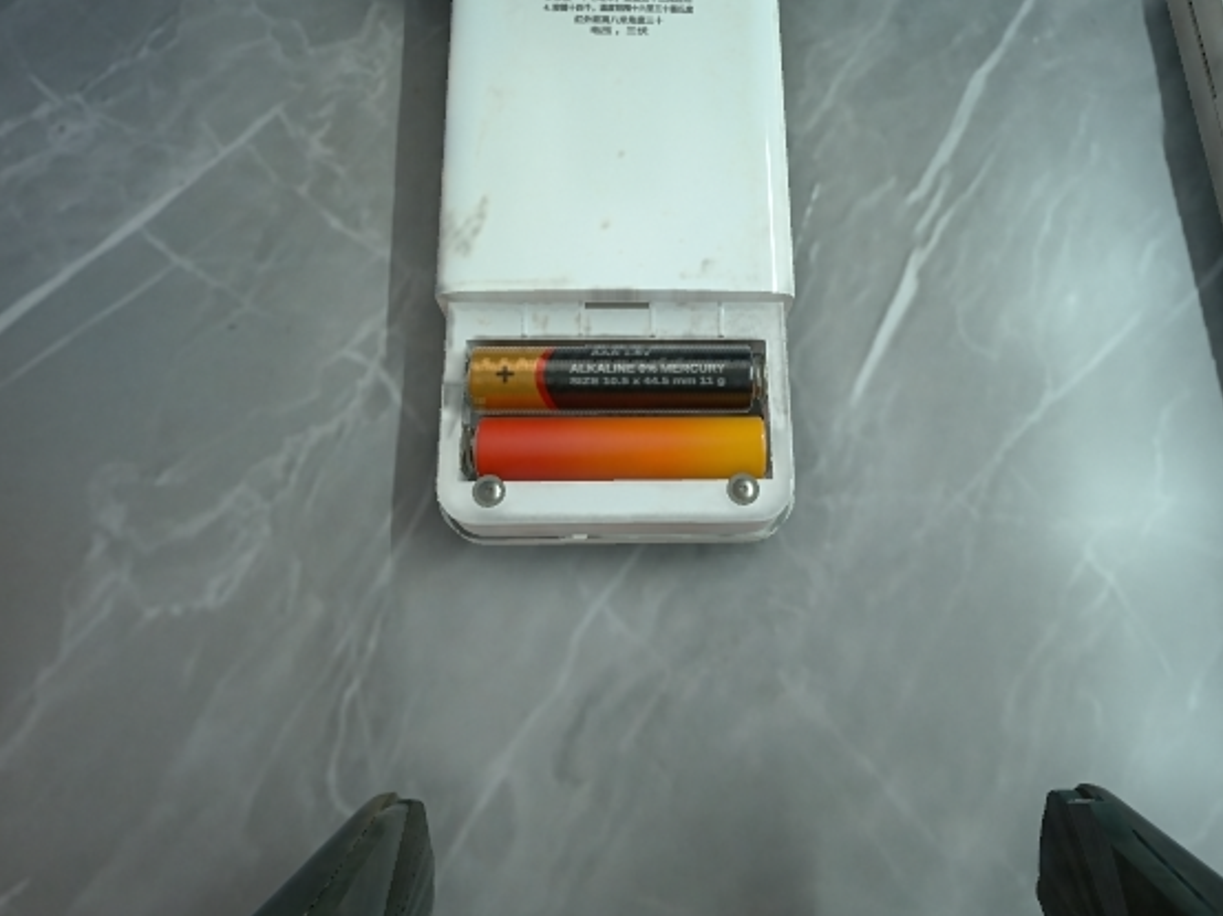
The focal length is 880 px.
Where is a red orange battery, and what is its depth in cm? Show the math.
Location: (725, 458)
Opposite edges: (472, 449), (768, 449)
Apparent span = 768 − 472 = 296 px
Real span ≈ 4.3 cm
Distance from the camera = focal length × real span / apparent span = 880 × 4.3 / 296 = 12.8 cm
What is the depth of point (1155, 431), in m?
0.150
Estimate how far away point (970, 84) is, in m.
0.168
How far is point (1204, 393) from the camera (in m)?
0.152
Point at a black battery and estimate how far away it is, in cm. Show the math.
Location: (685, 380)
Opposite edges: (466, 379), (754, 379)
Apparent span = 754 − 466 = 288 px
Real span ≈ 4.3 cm
Distance from the camera = focal length × real span / apparent span = 880 × 4.3 / 288 = 13.1 cm
